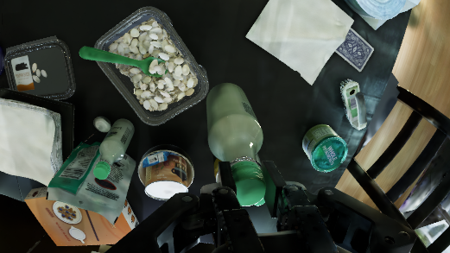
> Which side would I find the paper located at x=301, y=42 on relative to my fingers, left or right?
right
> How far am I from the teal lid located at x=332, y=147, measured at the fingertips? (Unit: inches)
The gap is 15.7 in.
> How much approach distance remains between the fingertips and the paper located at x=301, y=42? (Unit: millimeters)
Roughly 320 mm.
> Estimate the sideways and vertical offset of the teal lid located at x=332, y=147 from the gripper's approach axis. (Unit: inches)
It's 9.7 in to the right and 3.7 in down in the gripper's frame.
